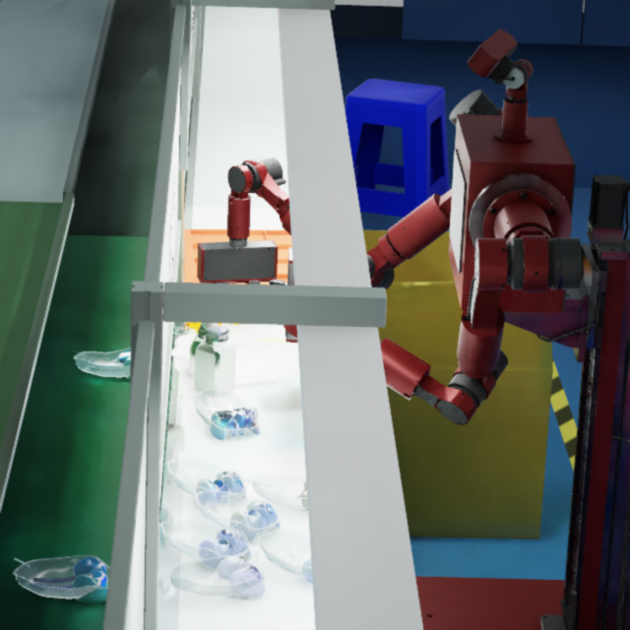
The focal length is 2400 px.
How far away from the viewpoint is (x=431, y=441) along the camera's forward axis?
569.7 centimetres

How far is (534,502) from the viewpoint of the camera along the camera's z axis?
575.9 cm

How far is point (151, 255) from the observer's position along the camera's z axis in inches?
129.85

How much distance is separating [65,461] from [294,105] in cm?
77.7

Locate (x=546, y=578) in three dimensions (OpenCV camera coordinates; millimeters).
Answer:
(541, 615, 5600)

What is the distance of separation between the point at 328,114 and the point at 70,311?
3.888 feet

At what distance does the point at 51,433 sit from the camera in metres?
4.412

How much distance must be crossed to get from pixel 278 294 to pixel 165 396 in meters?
0.985

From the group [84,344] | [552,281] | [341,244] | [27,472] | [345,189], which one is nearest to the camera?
[341,244]

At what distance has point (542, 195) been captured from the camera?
407.5 centimetres

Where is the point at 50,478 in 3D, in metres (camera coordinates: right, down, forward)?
(-0.465, 0.289, 4.222)

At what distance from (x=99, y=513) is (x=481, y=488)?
181.9 cm

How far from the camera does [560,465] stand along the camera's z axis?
6225 mm

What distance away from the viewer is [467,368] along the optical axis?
13.564 ft

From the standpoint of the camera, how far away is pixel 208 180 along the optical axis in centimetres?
592.8

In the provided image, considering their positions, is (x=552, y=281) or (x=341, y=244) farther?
(x=552, y=281)

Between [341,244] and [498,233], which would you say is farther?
[498,233]
